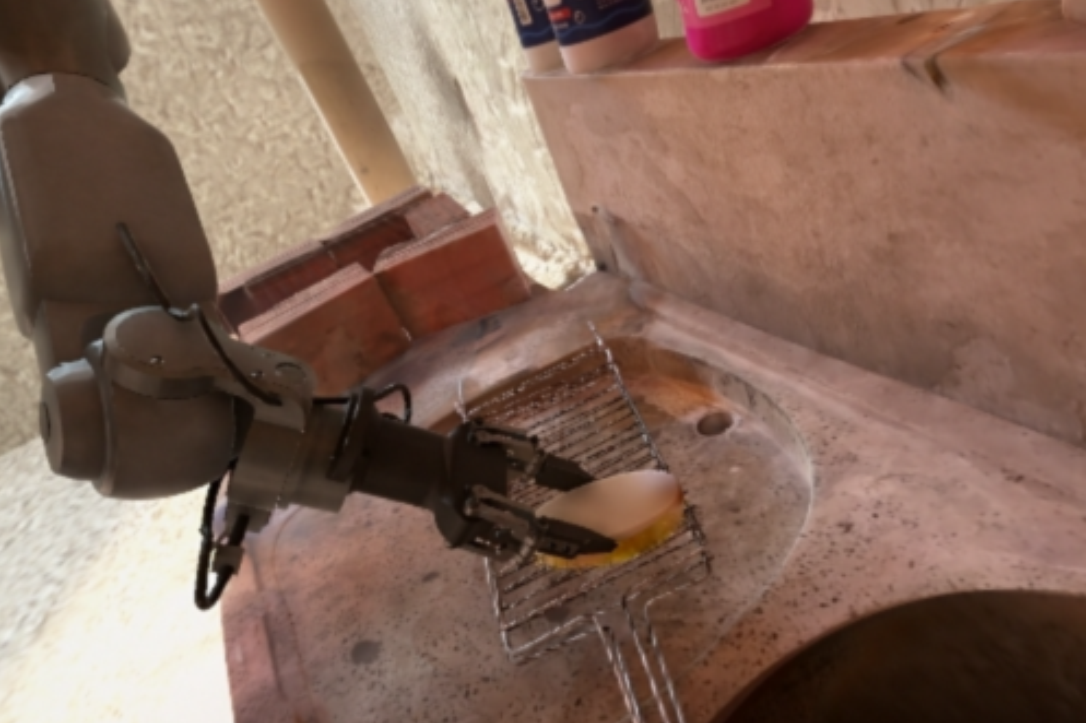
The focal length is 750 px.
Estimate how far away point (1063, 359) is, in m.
0.475
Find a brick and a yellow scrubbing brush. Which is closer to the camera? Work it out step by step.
Brick: pixel (481, 267), depth ≈ 103.9 cm
Yellow scrubbing brush: pixel (634, 520), depth ≈ 51.9 cm
Comparison: 51.9 < 103.9
Closer: yellow scrubbing brush
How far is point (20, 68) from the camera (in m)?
0.481
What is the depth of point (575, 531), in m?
0.495
